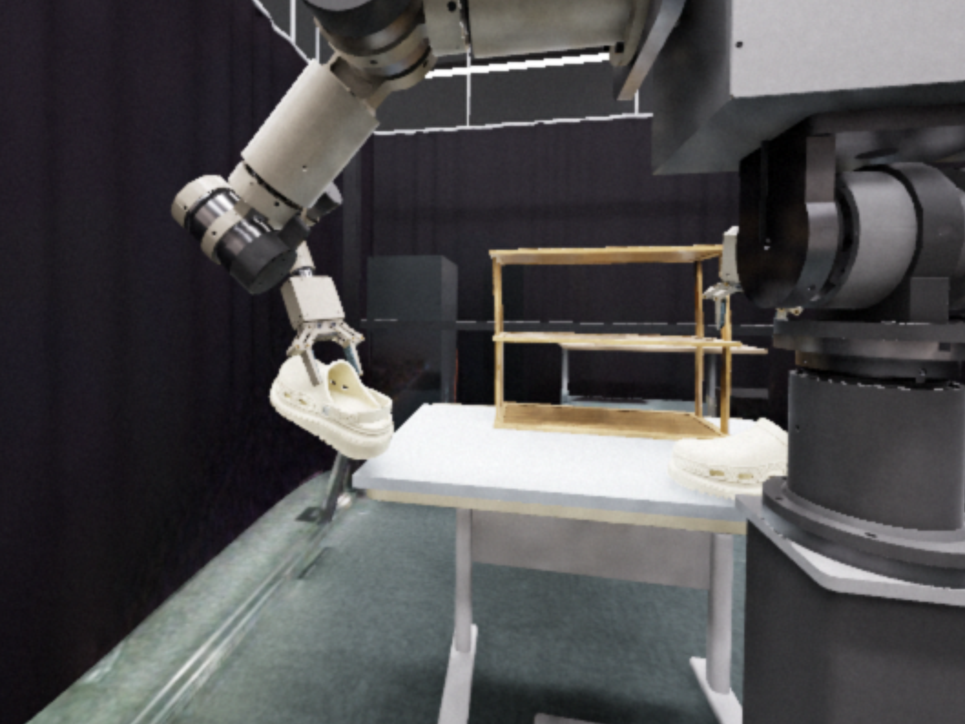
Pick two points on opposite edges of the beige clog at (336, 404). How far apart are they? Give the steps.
Physical span: about 11.9 cm
Edges: (317, 435), (357, 372)
Span in the image = sqrt((357 - 317)^2 + (435 - 372)^2) = 75 px
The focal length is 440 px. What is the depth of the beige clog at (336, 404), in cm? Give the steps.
Depth = focal length * physical span / span in the image = 440 * 11.9 / 75 = 69.8 cm
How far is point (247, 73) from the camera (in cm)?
168.8
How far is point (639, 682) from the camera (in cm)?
105.1
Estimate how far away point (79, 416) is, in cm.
103.6
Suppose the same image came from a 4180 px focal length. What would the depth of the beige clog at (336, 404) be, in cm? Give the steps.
Depth = focal length * physical span / span in the image = 4180 * 11.9 / 75 = 663.2 cm
